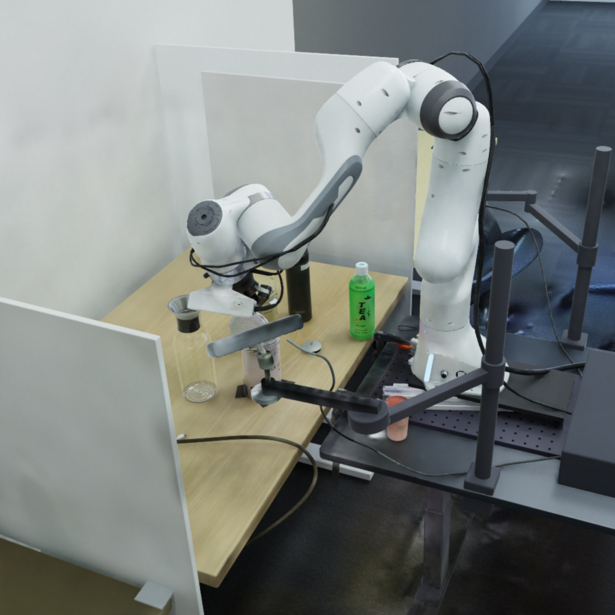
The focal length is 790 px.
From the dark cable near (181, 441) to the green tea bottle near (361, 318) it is 57 cm.
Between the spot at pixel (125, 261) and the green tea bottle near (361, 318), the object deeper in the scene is the spot at pixel (125, 261).
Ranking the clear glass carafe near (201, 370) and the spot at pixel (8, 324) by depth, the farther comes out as the clear glass carafe near (201, 370).
